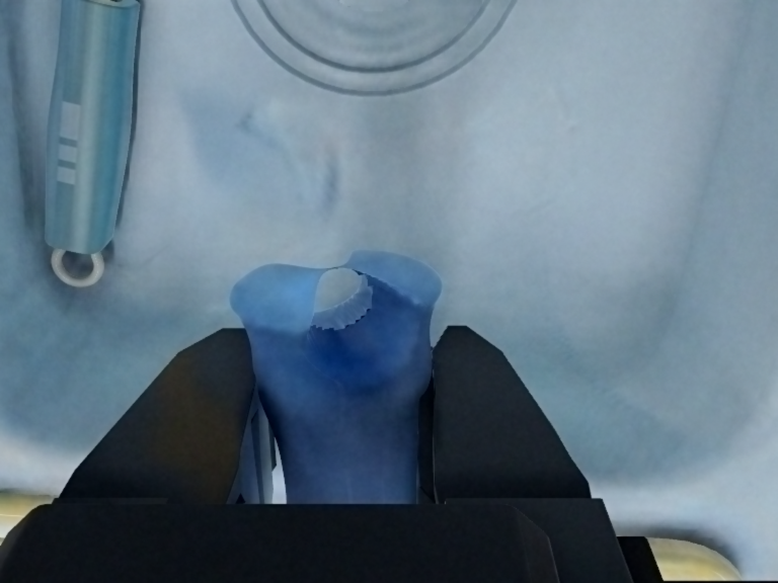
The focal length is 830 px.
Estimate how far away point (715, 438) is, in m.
0.181
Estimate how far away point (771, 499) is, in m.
0.177
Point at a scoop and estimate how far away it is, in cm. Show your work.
Location: (358, 366)
Opposite edges: (256, 376), (430, 376)
Size in the image = 430 - 256 = 174 px
True size ≈ 2.0 cm
Depth = focal length * true size / size in the image = 830 * 2.0 / 174 = 9.5 cm
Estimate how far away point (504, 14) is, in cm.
19.1
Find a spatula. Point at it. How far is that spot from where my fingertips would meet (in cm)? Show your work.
Where the fingertips would meet: pixel (346, 401), depth ≈ 11.4 cm
Spatula: pixel (92, 55), depth ≈ 17.6 cm
Ahead = object depth - fingertip depth = 17.6 - 11.4 = 6.2 cm
Right of the fingertips ≈ -5.7 cm
Down from the fingertips ≈ -6.6 cm
Distance = sqrt(ahead^2 + right^2 + down^2) = sqrt(6.2^2 + (-5.7)^2 + (-6.6)^2) = 10.7 cm
